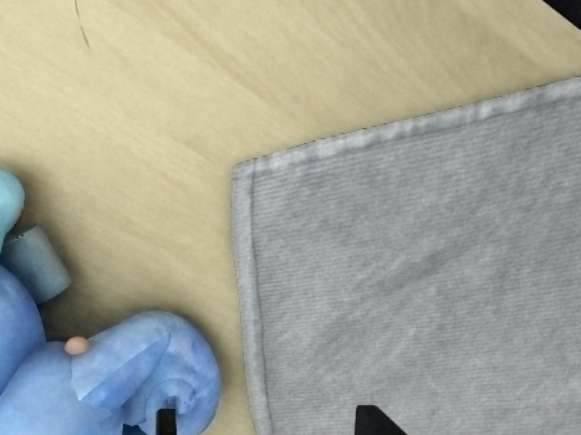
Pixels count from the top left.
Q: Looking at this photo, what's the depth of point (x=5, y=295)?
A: ~20.2 cm.
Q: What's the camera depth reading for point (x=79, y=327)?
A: ~28.1 cm.
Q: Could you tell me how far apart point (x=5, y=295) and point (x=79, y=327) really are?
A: ~8.6 cm.
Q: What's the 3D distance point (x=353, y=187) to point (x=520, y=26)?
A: ~11.0 cm.
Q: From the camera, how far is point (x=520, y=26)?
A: ~28.8 cm.
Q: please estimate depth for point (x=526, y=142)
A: ~30.3 cm.
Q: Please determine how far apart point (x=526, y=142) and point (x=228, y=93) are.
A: ~16.6 cm.
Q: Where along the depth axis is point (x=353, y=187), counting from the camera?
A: ~29.0 cm.
